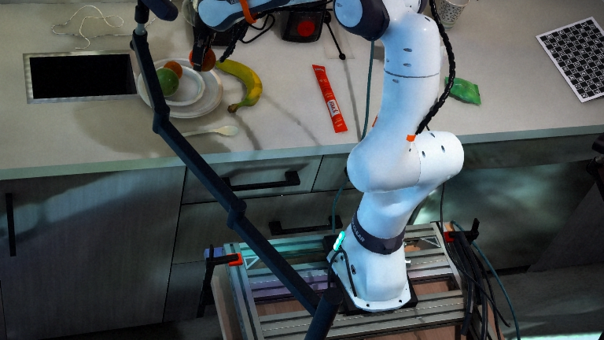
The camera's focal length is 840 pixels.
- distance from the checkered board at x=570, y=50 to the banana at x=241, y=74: 1.1 metres
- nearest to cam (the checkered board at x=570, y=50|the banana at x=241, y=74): the banana
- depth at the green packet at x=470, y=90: 2.4 metres
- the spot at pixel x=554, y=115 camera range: 2.5 metres
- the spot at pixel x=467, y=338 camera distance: 1.9 metres
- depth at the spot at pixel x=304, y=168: 2.3 metres
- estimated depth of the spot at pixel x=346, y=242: 1.9 metres
